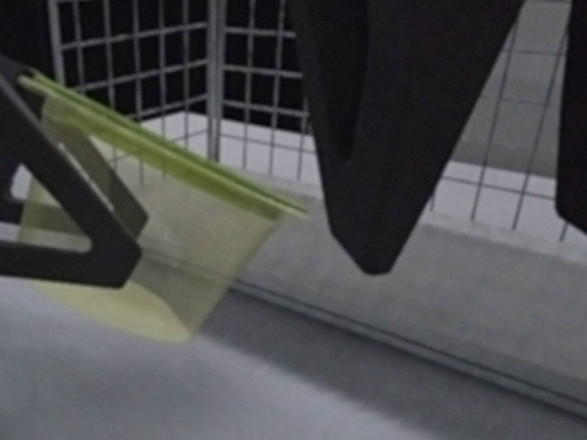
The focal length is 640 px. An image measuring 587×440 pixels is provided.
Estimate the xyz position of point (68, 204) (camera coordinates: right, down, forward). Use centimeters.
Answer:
(-6.5, -0.5, 17.9)

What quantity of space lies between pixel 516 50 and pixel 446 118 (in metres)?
0.347

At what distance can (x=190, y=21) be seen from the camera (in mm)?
1529

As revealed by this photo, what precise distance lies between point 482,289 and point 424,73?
27.9 centimetres

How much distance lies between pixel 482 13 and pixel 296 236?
31.6 cm

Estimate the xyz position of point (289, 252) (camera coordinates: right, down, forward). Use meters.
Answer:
(-0.003, 0.018, 0.355)

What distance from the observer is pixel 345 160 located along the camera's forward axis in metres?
0.090

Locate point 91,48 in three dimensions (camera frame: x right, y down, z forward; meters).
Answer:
(-0.442, -0.374, 1.403)

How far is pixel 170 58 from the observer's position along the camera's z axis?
1541mm

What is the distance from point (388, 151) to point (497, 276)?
28.8cm

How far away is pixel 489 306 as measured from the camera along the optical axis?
1.026 ft

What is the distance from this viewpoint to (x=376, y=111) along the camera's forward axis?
75mm

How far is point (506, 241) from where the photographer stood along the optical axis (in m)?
0.393

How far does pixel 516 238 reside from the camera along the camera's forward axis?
1.310 feet

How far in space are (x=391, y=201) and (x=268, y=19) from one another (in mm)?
1474

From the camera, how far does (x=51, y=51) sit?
53.23 inches

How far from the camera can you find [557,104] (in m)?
0.389
